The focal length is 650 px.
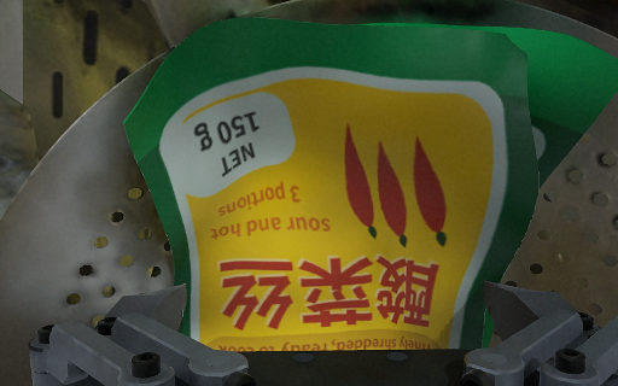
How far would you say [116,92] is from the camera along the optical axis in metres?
0.212

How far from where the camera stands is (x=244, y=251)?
247 mm

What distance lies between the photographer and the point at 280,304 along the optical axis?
9.82 inches

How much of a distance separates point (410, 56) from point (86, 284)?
0.478ft

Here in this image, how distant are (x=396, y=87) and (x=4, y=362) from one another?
0.549 feet

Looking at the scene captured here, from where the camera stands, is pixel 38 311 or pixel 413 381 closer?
pixel 413 381

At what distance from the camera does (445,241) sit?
0.738 feet

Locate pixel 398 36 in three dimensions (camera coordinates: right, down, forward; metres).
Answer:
(0.028, -0.049, 0.205)

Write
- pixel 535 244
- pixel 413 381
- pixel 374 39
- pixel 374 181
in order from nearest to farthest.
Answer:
pixel 413 381 → pixel 374 39 → pixel 374 181 → pixel 535 244

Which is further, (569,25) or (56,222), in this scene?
(56,222)

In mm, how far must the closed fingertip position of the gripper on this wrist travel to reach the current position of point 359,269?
13

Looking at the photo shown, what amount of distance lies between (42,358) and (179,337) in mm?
37

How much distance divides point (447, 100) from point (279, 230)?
0.253ft

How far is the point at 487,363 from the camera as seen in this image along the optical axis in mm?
121

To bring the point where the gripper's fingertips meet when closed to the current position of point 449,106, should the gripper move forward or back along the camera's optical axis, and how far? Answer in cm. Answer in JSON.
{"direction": "back", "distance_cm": 2.4}

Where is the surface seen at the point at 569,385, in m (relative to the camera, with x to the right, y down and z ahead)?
(0.045, 0.034, 0.114)

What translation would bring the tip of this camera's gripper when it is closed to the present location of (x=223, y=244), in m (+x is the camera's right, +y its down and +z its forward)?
(-0.041, -0.011, 0.012)

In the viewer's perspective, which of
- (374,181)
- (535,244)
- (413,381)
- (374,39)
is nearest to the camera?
(413,381)

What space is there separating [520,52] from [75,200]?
160 millimetres

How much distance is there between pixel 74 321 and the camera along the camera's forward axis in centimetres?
14.4

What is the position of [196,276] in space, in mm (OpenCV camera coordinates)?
(-44, 32, 251)

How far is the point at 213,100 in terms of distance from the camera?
21.5 centimetres

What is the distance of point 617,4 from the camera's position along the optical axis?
292 millimetres

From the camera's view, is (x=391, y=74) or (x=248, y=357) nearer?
(x=248, y=357)

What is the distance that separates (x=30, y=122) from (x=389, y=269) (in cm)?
15.9

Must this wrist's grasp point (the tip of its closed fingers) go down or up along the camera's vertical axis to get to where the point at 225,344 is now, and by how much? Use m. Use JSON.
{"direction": "down", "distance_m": 0.029}

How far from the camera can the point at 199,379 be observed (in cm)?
11.8
